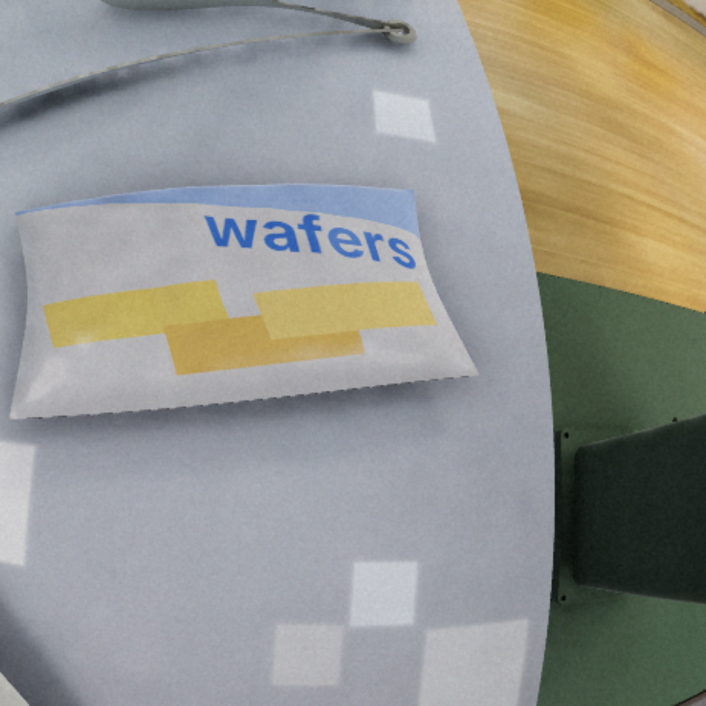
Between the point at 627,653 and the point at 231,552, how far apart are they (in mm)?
551

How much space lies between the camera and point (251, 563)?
0.338 ft

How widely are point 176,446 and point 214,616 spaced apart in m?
0.043

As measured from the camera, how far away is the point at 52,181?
12.2 centimetres

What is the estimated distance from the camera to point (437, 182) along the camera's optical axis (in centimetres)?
15.1

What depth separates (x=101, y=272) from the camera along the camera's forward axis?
98mm

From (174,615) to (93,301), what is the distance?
77mm

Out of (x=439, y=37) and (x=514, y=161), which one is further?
(x=514, y=161)

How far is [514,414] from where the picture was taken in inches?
5.15

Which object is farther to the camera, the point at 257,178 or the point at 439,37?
the point at 439,37

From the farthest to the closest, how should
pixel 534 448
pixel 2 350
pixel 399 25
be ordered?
pixel 399 25, pixel 534 448, pixel 2 350

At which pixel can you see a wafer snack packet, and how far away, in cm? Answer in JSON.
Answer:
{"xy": [355, 288], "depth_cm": 11.0}

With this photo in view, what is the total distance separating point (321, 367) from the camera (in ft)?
0.347

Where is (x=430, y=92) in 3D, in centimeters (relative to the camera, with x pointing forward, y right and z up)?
(16.7, 3.4, 10.3)

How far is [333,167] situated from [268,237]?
4.8 centimetres

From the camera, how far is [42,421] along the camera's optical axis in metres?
0.101

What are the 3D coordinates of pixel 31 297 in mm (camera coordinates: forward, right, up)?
(96, -78, 15)

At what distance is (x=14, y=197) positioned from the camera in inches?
4.61
